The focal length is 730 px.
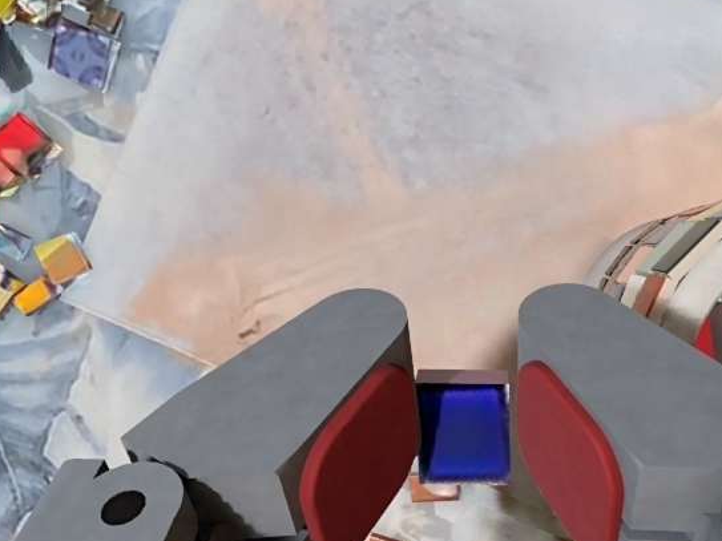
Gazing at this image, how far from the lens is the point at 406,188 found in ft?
1.08

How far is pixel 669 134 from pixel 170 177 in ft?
0.73

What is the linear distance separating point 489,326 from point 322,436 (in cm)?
21.9

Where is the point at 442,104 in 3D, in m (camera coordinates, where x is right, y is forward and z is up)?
(0.037, 0.326, 0.074)

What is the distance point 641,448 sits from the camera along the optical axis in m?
0.10

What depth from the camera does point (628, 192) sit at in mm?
315

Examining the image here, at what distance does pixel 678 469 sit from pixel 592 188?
23.4 cm

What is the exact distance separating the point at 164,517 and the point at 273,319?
0.779ft

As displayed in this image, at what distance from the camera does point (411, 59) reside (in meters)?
0.33

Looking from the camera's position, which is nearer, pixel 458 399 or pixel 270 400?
pixel 270 400

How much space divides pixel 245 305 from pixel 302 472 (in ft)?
0.76

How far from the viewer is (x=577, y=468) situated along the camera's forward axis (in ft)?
0.38

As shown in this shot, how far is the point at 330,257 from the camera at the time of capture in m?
0.34

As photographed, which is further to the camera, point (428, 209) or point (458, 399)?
point (428, 209)

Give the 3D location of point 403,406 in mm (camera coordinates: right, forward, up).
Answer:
(8, 135, -25)

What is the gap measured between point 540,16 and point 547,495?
244mm

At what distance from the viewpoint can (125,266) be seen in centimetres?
35.2

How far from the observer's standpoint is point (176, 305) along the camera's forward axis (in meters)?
0.35

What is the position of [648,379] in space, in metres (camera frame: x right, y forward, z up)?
(0.047, 0.114, -0.018)

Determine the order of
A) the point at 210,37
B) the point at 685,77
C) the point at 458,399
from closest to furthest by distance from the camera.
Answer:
1. the point at 458,399
2. the point at 685,77
3. the point at 210,37

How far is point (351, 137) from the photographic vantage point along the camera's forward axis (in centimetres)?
33.3

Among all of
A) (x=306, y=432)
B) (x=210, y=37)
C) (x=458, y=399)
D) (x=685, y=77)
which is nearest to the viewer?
(x=306, y=432)

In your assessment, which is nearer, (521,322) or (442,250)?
(521,322)
